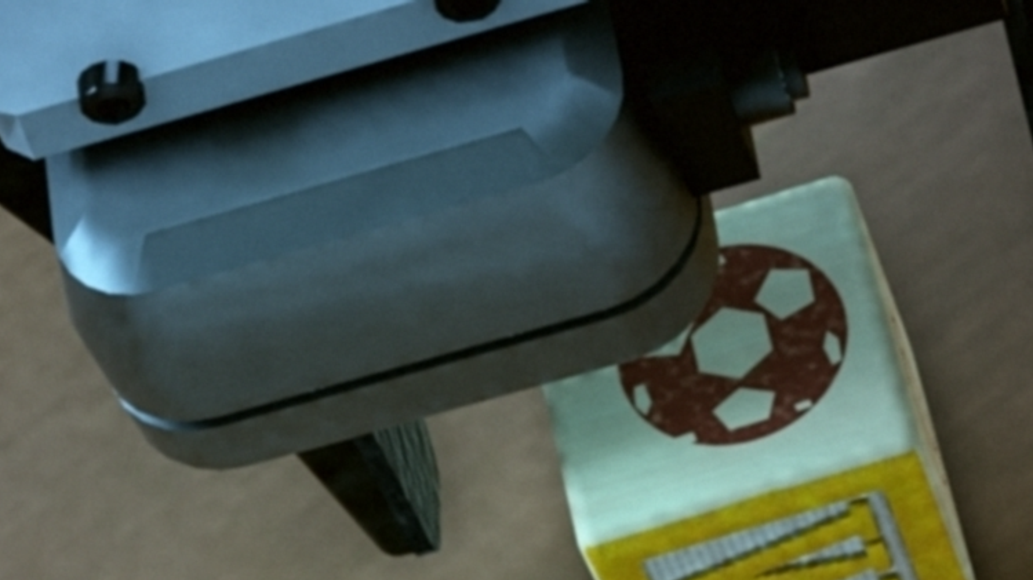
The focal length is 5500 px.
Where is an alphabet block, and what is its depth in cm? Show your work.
Pixel: (710, 518)
Opposite edges: (566, 495), (922, 391)
Size in the image = √((922 - 566)² + (495 - 391)²) = 371 px
Physical size ≈ 3.2 cm
Depth = focal length × physical size / size in the image = 5500 × 3.2 / 371 = 47.4 cm
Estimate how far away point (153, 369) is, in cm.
36.1
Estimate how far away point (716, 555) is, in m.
0.468
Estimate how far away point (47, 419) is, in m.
0.522
